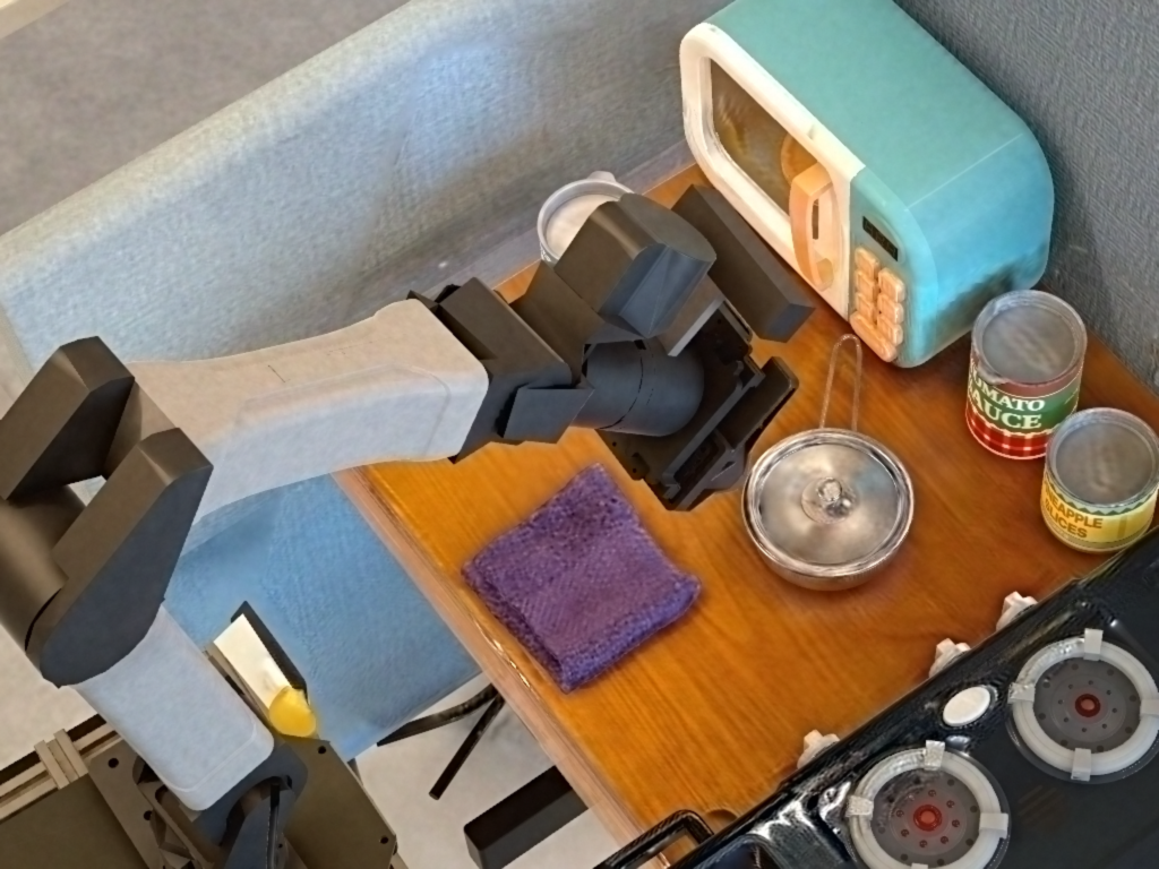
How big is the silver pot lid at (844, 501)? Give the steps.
True span ≈ 9.8 cm
Edge pixels: (743, 501), (914, 501)
Span in the image = 914 − 743 = 171 px
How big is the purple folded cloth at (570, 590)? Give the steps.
True span ≈ 10.1 cm
Edge pixels: (515, 637), (645, 528)
Span in the image = √((645 − 515)² + (637 − 528)²) = 170 px
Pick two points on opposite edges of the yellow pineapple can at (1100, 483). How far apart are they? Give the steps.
True span ≈ 8.5 cm
Edge pixels: (1092, 553), (1109, 407)
Span in the image = √((1109 − 1092)² + (553 − 407)²) = 147 px
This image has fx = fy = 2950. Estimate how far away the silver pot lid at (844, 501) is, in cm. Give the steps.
Depth = focal length × true span ÷ span in the image = 2950 × 9.8 ÷ 171 = 169.1 cm
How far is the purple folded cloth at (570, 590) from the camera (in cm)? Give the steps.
Depth = focal length × true span ÷ span in the image = 2950 × 10.1 ÷ 170 = 175.3 cm
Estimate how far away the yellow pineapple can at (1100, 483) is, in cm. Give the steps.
Depth = focal length × true span ÷ span in the image = 2950 × 8.5 ÷ 147 = 170.6 cm
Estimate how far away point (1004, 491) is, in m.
1.74
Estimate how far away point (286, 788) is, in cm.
152.1
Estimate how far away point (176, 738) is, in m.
1.44
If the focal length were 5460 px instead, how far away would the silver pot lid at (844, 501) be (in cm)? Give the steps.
Depth = focal length × true span ÷ span in the image = 5460 × 9.8 ÷ 171 = 312.9 cm
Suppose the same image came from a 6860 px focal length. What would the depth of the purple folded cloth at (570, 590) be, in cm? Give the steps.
Depth = focal length × true span ÷ span in the image = 6860 × 10.1 ÷ 170 = 407.6 cm
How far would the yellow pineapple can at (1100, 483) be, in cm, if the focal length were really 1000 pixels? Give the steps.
Depth = focal length × true span ÷ span in the image = 1000 × 8.5 ÷ 147 = 57.8 cm
